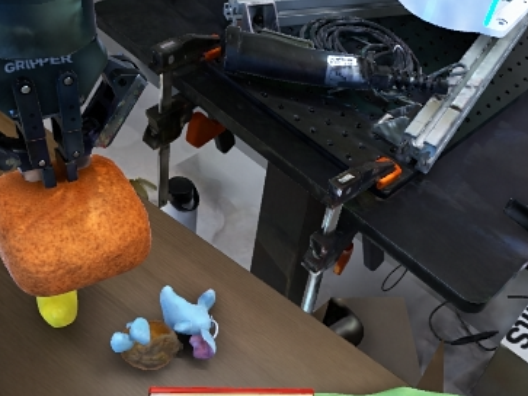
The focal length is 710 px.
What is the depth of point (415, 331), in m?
1.579
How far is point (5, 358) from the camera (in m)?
0.580
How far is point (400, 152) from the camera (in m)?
0.788
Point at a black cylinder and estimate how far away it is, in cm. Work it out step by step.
Location: (326, 69)
Edges: (221, 47), (449, 81)
Size in pixels = sqrt((449 - 221)^2 + (81 - 47)^2) = 231 px
Real size ≈ 26.0 cm
Depth = focal length * real size / size in pixels = 710 * 26.0 / 231 = 79.9 cm
